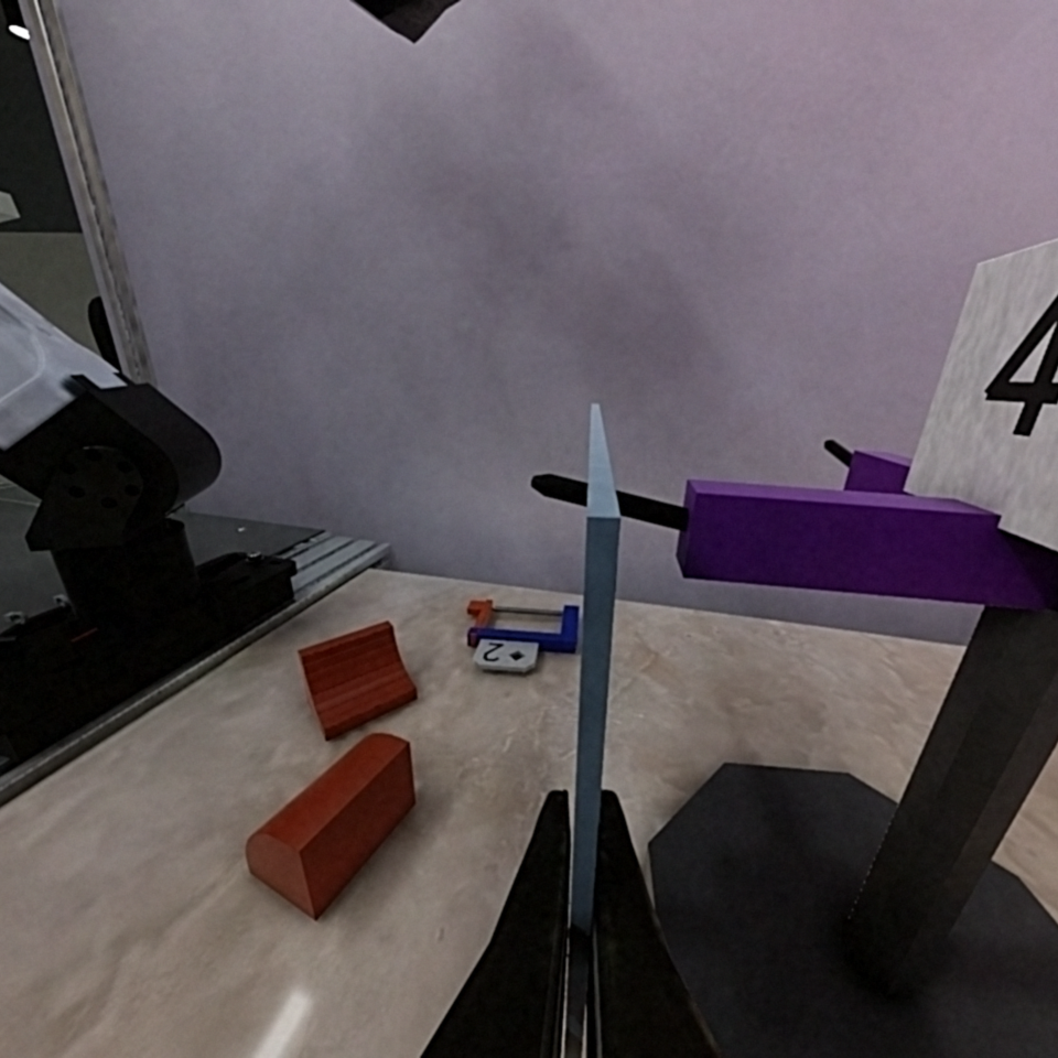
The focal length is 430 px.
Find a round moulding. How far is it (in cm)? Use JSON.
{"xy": [290, 853], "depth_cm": 15.5}
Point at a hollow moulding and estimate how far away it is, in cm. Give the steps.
Position in the image: (369, 667)
Edge pixels: (339, 636), (371, 720)
Apparent span = sqrt((371 - 339)**2 + (720 - 636)**2) = 90 px
True span ~ 5.6 cm
Distance from the camera = focal length * true span / apparent span = 430 * 5.6 / 90 = 26.8 cm
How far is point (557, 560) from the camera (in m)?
0.483
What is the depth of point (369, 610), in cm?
38.1
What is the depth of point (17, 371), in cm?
21.7
